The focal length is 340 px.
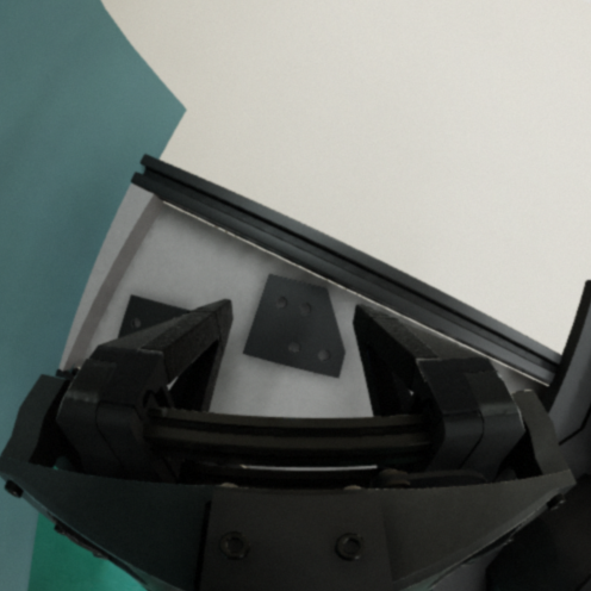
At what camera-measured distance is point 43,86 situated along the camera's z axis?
0.103 meters

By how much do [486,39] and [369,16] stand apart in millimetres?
500

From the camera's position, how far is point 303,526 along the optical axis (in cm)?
4.2

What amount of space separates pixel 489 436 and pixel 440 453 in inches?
0.52

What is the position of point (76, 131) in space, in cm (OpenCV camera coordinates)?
(-11.3, -8.1, 13.6)

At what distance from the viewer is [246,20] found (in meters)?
0.967

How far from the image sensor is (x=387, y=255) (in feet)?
3.058

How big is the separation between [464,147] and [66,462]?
1.180m

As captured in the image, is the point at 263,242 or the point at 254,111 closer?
the point at 263,242

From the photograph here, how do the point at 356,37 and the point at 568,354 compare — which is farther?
the point at 356,37

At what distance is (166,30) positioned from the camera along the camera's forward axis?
972 millimetres

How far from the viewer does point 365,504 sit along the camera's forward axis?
4.5 cm

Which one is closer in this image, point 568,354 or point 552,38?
point 568,354

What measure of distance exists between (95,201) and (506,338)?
0.840 feet

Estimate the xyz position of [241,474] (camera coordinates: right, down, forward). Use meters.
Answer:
(-0.017, 0.057, 0.098)

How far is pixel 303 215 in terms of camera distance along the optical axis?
3.080 ft

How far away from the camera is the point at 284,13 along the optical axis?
38.06 inches

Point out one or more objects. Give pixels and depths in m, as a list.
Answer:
- bracket plate (309,336): 0.194 m
